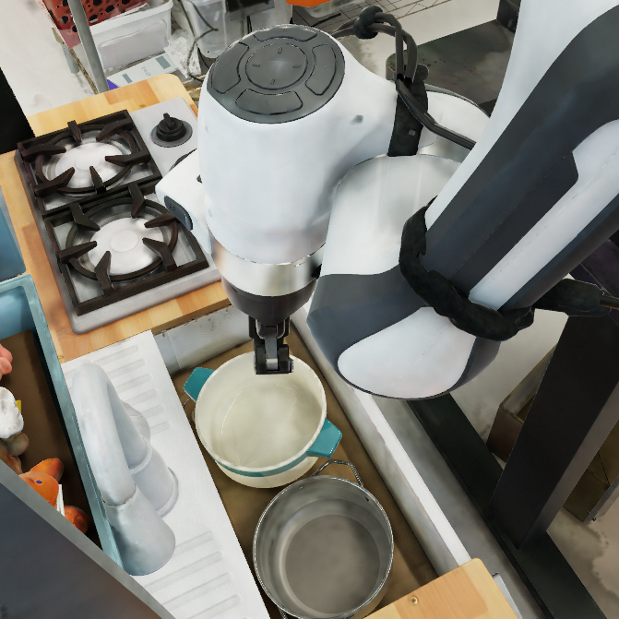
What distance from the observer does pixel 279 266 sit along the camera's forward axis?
45.7 cm

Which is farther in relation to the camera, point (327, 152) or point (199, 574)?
point (199, 574)

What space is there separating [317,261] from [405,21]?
1734 millimetres

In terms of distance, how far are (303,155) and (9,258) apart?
40.7cm

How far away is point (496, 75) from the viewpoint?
2.214ft

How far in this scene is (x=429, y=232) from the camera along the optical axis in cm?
29.8

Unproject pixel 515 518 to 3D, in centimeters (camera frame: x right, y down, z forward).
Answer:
(29.9, 30.4, 104.2)

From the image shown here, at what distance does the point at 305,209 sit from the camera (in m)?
0.40

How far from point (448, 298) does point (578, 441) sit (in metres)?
0.56

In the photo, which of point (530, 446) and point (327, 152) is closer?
point (327, 152)

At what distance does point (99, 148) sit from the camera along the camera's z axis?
0.83 meters

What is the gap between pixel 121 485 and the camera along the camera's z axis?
1.296 feet

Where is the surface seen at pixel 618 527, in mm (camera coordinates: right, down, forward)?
(488, 343, 1133)

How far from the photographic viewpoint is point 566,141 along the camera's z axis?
9.29 inches

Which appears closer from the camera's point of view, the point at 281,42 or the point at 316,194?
the point at 281,42

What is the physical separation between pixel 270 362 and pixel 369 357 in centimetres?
21.8

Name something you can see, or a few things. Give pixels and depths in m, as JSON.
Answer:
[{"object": "grey faucet spout", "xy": [148, 529], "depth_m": 0.414}, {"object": "silver metal pot", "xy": [338, 561], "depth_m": 0.651}]

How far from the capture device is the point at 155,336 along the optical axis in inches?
27.84
